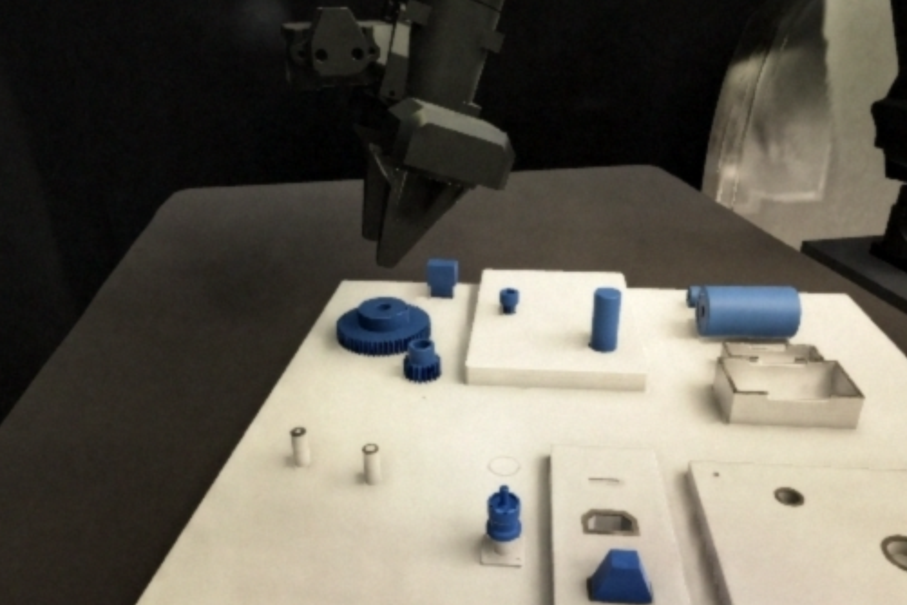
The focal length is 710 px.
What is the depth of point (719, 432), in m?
0.37
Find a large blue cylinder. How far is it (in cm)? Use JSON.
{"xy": [766, 308], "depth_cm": 44.6}
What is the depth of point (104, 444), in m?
0.38
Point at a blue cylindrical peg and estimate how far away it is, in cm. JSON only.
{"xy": [601, 303], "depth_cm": 40.9}
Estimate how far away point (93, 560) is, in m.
0.30
